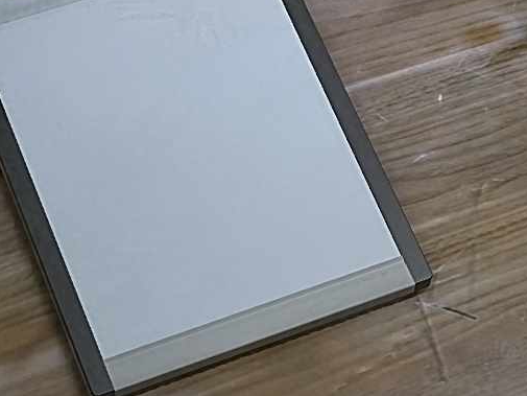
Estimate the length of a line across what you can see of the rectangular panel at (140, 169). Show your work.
True size: about 21.8 cm
Edge pixels: (19, 217), (346, 90)
Size in the image = sqrt((346 - 19)^2 + (217 - 90)^2) = 351 px
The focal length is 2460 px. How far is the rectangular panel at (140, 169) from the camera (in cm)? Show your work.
Distance = focal length * true size / size in the image = 2460 * 21.8 / 351 = 152.8 cm
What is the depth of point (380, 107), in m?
1.570
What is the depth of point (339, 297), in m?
1.479
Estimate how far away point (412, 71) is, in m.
1.588
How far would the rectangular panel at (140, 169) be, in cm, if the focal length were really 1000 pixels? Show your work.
Distance = focal length * true size / size in the image = 1000 * 21.8 / 351 = 62.1 cm
